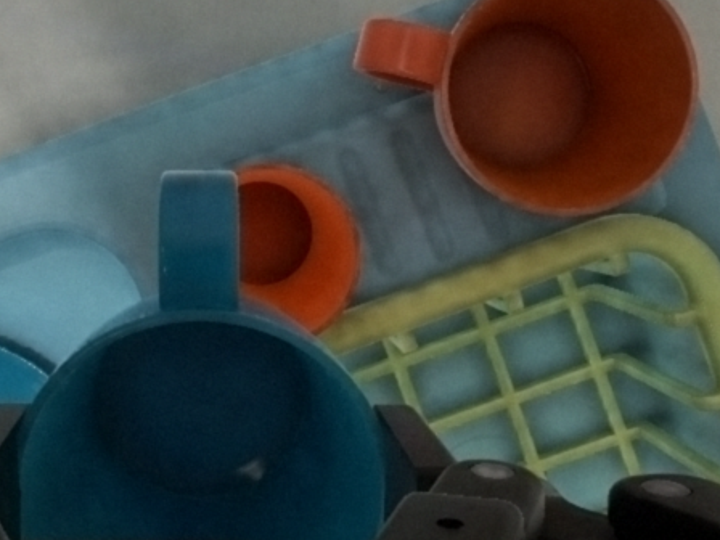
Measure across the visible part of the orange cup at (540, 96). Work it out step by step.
Actual size ≈ 6.0 cm
Edges: (440, 130), (693, 46)
Size in pixels = √((693 − 440)² + (130 − 46)²) = 267 px
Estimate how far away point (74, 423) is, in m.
0.178
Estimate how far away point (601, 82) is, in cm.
26.0
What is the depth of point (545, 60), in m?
0.264
